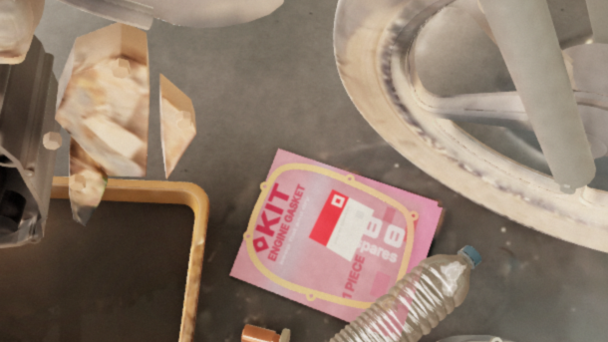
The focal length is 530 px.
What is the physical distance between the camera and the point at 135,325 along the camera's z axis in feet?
2.367

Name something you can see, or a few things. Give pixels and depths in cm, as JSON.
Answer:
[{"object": "pink gasket packet", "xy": [337, 221], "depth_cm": 80.4}]

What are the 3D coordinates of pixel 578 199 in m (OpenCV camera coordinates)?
(0.357, 0.038, 0.692)

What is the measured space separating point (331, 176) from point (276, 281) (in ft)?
0.595

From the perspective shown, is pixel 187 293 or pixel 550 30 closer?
pixel 550 30

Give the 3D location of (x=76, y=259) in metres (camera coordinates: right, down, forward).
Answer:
(-0.322, 0.125, 0.747)

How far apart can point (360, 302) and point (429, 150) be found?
0.786 feet

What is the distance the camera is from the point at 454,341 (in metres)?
0.695

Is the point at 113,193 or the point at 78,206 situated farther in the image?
the point at 113,193

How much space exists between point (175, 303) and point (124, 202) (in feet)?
0.548

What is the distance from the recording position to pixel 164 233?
76.1 cm

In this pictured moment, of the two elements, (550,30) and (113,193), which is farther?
(113,193)

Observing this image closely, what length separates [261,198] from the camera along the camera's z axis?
0.812 metres

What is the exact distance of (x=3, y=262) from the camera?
0.743m

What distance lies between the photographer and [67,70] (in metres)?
0.428

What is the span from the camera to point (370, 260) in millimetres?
787

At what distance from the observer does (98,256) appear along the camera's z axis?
74.9cm

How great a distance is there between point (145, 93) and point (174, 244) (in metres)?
0.377
